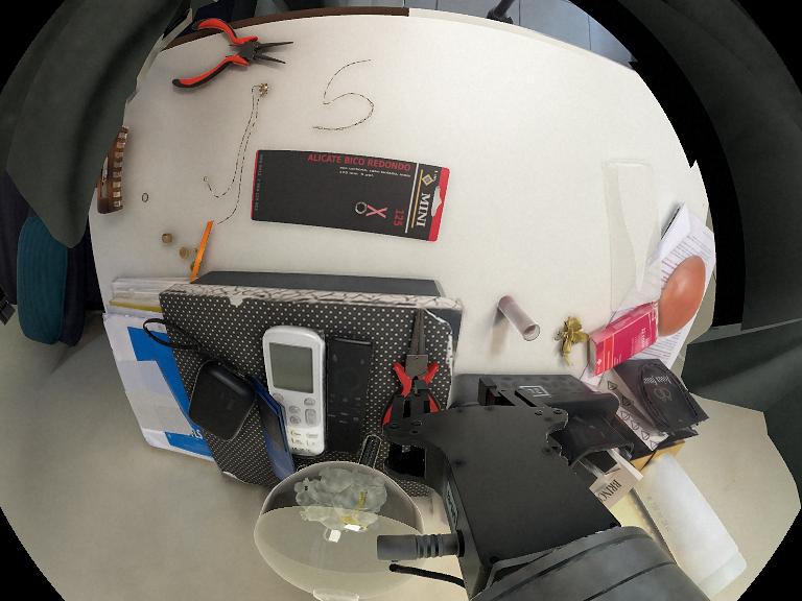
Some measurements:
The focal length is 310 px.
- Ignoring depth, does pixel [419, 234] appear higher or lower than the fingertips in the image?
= higher
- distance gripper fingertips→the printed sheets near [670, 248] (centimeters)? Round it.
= 38
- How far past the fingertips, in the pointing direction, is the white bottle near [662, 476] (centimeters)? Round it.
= 3
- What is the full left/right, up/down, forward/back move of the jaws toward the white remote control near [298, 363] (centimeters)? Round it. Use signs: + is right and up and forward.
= (-11, 1, 3)
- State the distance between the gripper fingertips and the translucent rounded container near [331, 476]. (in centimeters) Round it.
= 12
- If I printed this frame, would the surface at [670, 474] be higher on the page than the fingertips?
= no
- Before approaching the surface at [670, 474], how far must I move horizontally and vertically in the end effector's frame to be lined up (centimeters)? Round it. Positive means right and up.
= (32, -17)
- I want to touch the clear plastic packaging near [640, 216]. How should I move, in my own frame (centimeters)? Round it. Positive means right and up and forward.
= (25, 15, 9)
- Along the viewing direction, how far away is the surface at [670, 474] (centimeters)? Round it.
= 25
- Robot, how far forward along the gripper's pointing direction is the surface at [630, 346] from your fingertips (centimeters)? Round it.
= 13
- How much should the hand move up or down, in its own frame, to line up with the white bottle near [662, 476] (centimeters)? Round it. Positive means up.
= -17
